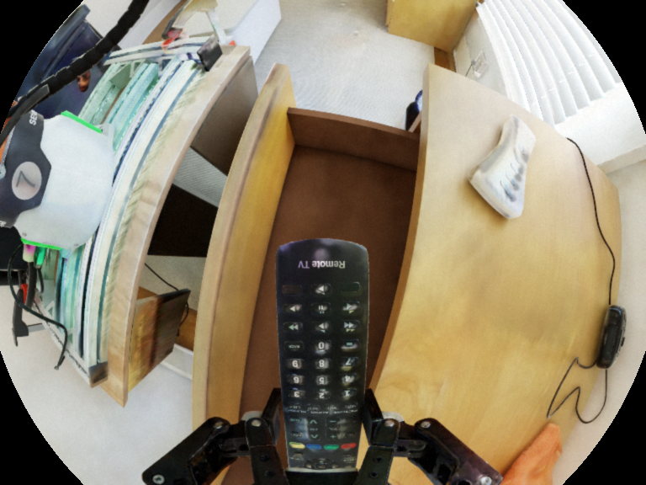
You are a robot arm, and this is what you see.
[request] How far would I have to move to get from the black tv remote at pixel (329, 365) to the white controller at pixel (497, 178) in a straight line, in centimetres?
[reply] 20.3
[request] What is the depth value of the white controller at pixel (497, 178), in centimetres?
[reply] 16.4
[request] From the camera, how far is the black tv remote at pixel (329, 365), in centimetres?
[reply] 11.6
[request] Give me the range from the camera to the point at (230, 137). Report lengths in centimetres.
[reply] 32.7
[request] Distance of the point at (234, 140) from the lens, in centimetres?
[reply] 34.3
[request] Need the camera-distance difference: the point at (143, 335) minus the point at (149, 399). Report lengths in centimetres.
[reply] -25.5
